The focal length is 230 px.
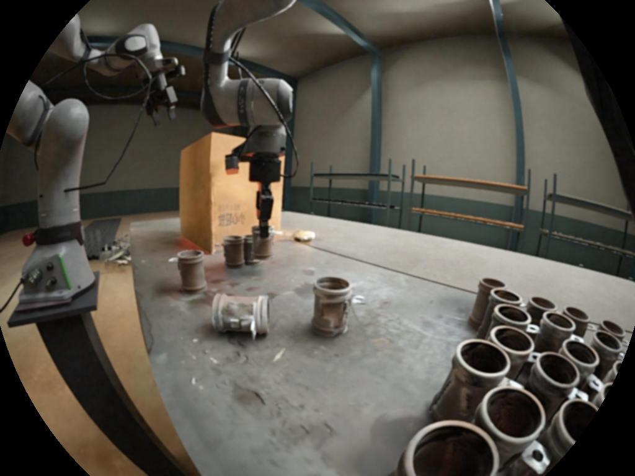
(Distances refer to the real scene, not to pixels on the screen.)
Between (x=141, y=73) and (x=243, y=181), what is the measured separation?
1.681 ft

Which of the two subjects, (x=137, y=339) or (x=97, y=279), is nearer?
(x=97, y=279)

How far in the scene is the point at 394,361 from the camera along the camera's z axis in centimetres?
25.8

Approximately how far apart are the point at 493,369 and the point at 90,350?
0.697 metres

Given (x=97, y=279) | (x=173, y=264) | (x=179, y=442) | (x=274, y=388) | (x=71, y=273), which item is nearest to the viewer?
(x=274, y=388)

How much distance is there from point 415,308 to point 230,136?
0.694 metres

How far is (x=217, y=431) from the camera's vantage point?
0.461 feet

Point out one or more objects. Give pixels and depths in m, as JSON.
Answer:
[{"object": "head tube", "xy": [264, 252], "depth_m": 0.530}]

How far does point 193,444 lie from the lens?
0.118 metres

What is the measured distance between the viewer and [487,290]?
0.297 meters

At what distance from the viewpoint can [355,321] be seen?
35.8 cm

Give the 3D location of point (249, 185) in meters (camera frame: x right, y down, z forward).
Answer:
(-0.234, -0.181, 0.745)

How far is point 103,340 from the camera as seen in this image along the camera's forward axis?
3.648 feet

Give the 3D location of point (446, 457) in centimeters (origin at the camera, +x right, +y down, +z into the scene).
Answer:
(8.6, 14.6, 8.1)

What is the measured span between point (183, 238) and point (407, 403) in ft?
3.044

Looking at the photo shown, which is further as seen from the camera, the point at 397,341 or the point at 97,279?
the point at 97,279

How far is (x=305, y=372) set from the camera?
9.37 inches

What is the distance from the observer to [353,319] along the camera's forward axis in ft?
1.199
